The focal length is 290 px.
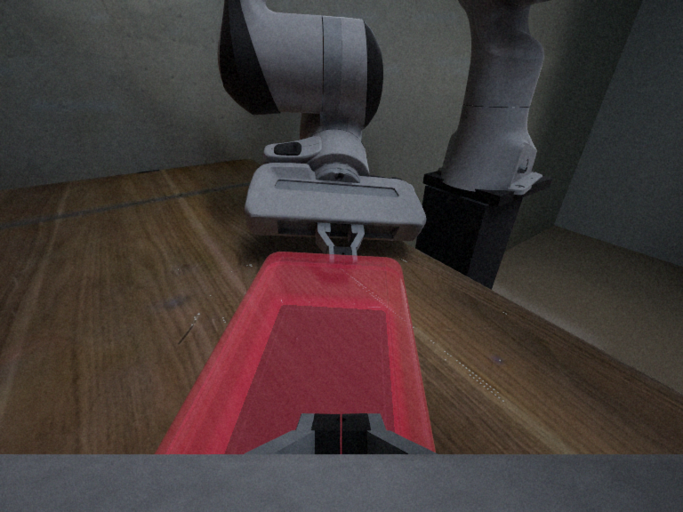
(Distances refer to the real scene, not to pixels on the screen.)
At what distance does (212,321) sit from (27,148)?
632mm

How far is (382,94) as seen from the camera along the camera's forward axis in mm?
982

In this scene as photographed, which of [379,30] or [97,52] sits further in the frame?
[379,30]

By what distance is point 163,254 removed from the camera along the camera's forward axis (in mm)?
365

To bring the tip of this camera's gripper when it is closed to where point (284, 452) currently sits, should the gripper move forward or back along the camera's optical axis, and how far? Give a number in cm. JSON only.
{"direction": "back", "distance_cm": 3.1}

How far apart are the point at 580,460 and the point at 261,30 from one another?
1.229 feet

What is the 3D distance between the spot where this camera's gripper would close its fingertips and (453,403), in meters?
0.121

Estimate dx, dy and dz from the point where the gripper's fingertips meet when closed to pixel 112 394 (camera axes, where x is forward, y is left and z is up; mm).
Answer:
(91, 158, -28)

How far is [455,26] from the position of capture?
3.416 ft

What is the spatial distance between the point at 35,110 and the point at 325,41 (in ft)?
2.019

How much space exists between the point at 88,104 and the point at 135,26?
18.1 centimetres

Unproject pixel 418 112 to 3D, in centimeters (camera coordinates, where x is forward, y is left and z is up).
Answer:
(110.5, -29.0, 54.1)

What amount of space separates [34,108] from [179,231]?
1.439ft

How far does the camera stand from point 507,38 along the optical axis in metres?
0.454

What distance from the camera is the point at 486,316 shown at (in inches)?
10.83

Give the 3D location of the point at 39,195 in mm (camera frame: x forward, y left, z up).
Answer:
(544, 560, 113)

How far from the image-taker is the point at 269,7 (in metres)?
0.697

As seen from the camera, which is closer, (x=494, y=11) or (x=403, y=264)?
(x=403, y=264)

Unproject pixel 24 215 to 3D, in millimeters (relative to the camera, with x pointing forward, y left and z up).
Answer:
(463, 500, 64)

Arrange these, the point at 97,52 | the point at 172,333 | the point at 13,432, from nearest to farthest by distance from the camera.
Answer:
the point at 13,432 → the point at 172,333 → the point at 97,52

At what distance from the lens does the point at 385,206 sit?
1.089 ft

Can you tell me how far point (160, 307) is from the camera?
0.281 meters

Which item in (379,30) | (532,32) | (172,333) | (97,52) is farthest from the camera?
(532,32)

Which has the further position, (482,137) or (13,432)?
(482,137)

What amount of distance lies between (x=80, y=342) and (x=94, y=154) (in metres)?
0.570

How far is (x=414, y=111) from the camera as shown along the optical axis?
109.3 centimetres

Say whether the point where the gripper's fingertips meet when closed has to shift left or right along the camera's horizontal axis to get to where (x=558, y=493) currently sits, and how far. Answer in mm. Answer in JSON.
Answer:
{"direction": "right", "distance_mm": 38}
